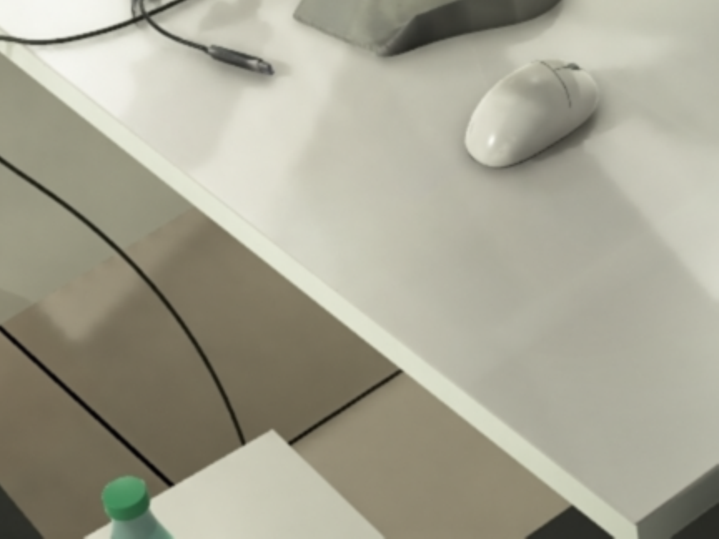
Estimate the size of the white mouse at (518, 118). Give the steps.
True size ≈ 9.8 cm
Opposite edges: (468, 152), (587, 72)
Apparent size = √((587 - 468)² + (152 - 72)²) = 143 px
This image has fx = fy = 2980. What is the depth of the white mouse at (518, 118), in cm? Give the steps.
Distance from the camera = focal length · true size / apparent size = 2980 · 9.8 / 143 = 204.2 cm
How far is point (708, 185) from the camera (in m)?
1.934
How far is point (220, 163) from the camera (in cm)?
204.6
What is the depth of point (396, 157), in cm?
201.6
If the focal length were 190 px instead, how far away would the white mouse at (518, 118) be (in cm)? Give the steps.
Distance from the camera = focal length · true size / apparent size = 190 · 9.8 / 143 = 13.0 cm
